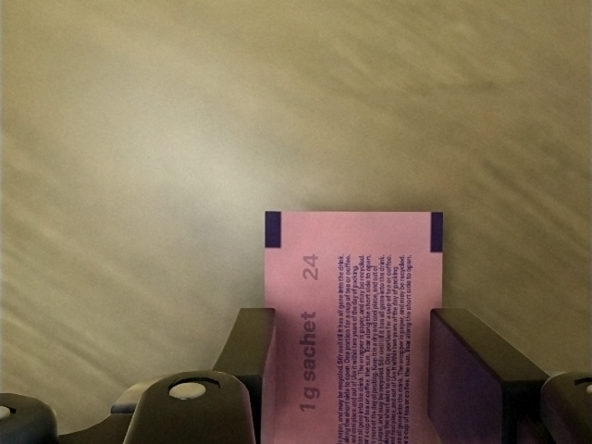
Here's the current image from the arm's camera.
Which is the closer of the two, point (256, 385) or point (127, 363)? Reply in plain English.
Point (256, 385).
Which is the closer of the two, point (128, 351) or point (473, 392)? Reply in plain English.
Point (473, 392).
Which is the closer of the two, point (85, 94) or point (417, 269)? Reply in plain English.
Point (417, 269).
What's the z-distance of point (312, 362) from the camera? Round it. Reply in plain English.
Roughly 4 inches.
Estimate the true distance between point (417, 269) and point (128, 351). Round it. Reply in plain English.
I get 3 inches.
